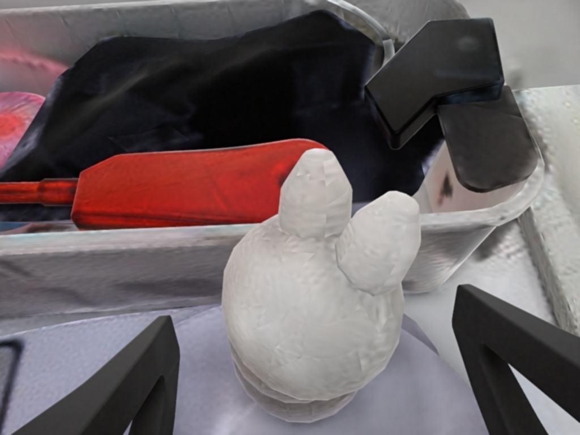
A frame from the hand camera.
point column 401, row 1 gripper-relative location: Right 50 millimeters / up 65 millimeters / forward 128 millimeters.
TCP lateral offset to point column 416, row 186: Right 40 millimeters.
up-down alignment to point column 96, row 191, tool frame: Up 16 millimeters.
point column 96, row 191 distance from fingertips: 83 millimeters.
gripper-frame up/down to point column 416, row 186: Up 13 millimeters.
